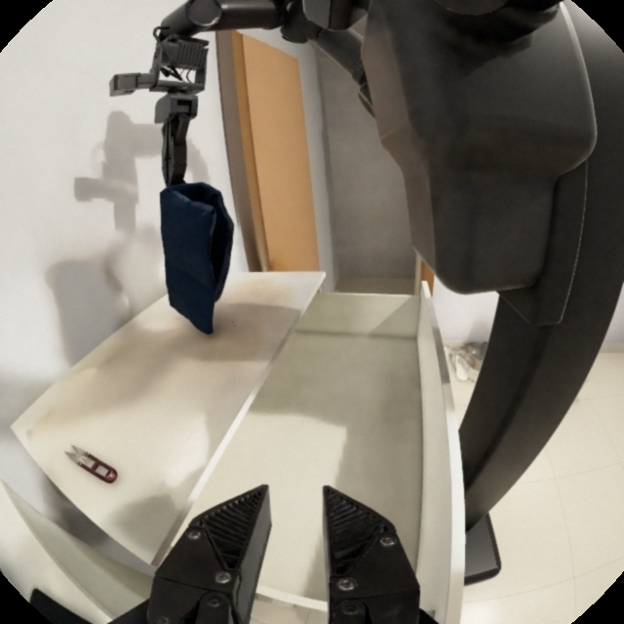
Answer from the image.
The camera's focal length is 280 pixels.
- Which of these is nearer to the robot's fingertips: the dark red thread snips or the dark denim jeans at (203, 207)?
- The dark red thread snips.
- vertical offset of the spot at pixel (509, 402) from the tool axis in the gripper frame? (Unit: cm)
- 2.1 cm down.
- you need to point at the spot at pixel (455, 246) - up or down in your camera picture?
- Up.
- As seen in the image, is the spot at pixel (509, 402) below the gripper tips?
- No.
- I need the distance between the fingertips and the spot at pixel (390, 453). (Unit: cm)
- 38.8 cm.
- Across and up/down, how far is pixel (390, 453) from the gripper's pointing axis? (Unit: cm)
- 14.7 cm right, then 11.2 cm down.
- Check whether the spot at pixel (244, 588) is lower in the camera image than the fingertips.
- Yes.
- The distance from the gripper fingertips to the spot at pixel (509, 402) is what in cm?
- 42.5 cm.
